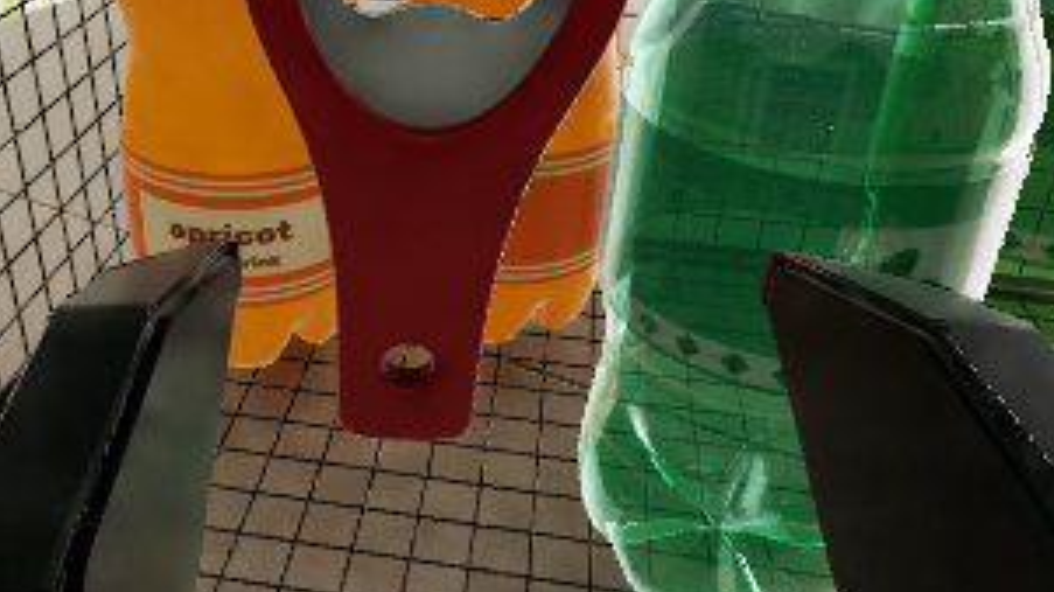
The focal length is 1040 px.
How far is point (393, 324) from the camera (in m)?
0.14
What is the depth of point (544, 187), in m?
0.26
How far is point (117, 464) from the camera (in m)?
0.06
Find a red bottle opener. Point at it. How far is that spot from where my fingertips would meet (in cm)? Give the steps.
Where the fingertips would meet: at (501, 265), depth ≈ 10.6 cm
Red bottle opener: at (376, 96), depth ≈ 13.1 cm
Forward = object depth − fingertip depth = 13.1 − 10.6 = 2.5 cm
Right of the fingertips ≈ -1.3 cm
Down from the fingertips ≈ -2.0 cm
Straight-line distance = √(forward² + right² + down²) = √(2.5² + (-1.3)² + (-2.0)²) = 3.5 cm
